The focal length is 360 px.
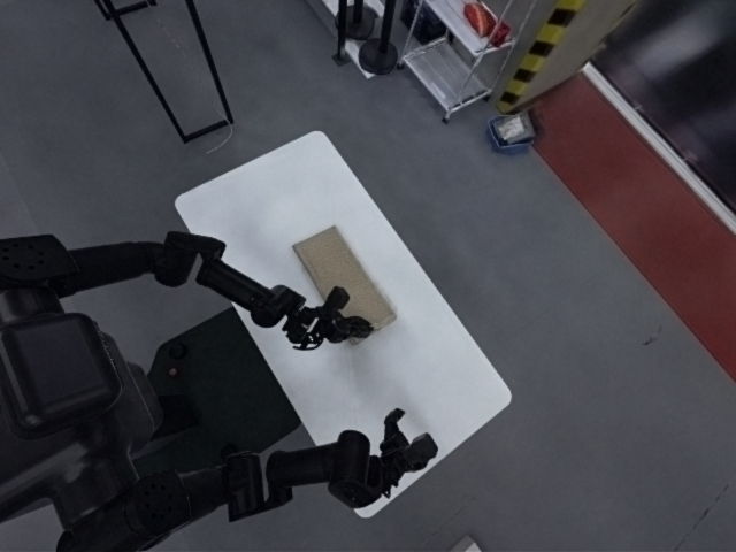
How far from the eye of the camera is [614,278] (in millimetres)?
2231

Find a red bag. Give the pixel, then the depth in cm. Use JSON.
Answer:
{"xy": [477, 15], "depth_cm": 205.1}

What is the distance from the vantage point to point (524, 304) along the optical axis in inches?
83.27

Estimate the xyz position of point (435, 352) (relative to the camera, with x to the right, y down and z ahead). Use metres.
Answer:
(0.221, 0.251, 1.174)

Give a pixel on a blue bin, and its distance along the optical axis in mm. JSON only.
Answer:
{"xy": [521, 146], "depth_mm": 2379}

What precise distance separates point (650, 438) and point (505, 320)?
0.990 metres

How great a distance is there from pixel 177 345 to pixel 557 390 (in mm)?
1940

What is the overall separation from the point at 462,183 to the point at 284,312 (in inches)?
69.80

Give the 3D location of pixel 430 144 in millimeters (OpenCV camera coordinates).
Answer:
(418, -877, 2382)

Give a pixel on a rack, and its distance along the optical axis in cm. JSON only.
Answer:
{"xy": [436, 86], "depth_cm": 242.4}

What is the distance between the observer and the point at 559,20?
6.176 ft

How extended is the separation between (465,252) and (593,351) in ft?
3.052

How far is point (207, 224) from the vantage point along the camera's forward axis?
1.218 meters

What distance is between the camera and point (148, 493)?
530 millimetres

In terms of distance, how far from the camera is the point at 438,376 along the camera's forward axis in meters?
1.153

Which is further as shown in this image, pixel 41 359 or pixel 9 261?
pixel 9 261

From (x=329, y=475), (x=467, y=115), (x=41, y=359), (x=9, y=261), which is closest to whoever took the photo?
(x=41, y=359)

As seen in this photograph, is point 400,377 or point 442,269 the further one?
point 442,269

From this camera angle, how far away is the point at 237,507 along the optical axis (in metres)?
0.760

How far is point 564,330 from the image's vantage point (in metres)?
2.092
